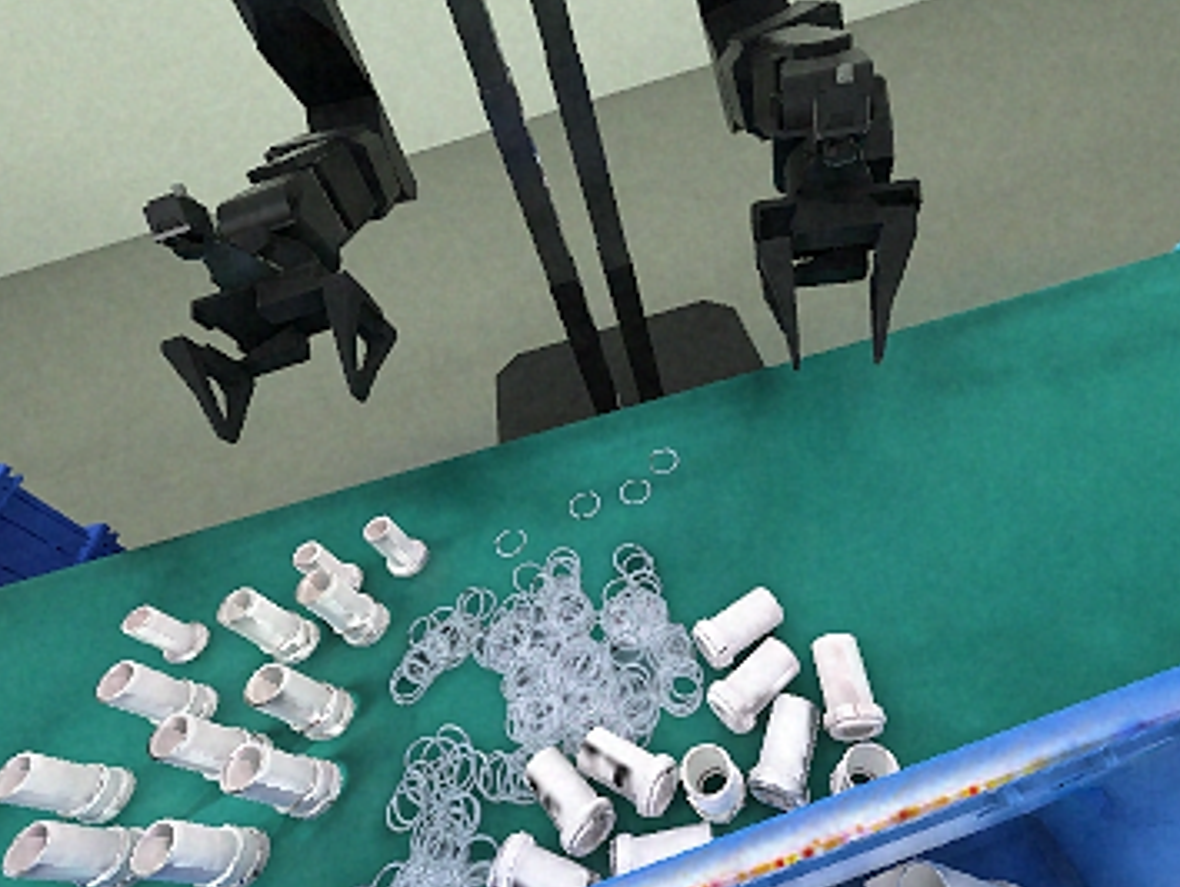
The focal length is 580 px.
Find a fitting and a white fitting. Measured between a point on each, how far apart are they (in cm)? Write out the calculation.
Fitting: pixel (311, 785), depth ≈ 33.5 cm
White fitting: pixel (728, 635), depth ≈ 33.8 cm
Gap across the image ≈ 25.5 cm
Depth gap = 33.8 − 33.5 = 0.3 cm
Straight-line distance = √(gap across the image² + depth gap²) = √(25.5² + 0.3²) = 25.5 cm
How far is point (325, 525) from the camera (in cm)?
49.0
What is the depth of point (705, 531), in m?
0.41
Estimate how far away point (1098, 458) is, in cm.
39.0
